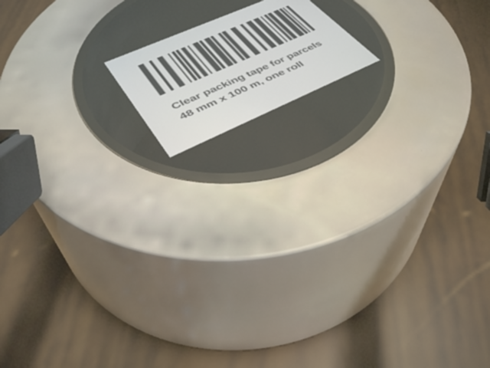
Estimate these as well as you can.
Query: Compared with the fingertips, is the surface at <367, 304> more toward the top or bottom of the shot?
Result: The surface at <367, 304> is closer to the bottom edge than the fingertips.
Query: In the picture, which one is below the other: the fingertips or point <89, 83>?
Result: The fingertips appear below point <89, 83> in the picture.
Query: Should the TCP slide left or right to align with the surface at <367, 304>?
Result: Easy: right.
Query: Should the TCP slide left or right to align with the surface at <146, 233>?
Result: Easy: left.
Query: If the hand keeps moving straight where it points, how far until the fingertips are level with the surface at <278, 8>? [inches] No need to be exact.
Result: Approximately 3in.
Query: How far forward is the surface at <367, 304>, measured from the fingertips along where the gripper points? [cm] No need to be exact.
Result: Approx. 4cm.
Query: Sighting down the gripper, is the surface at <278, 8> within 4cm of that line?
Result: yep
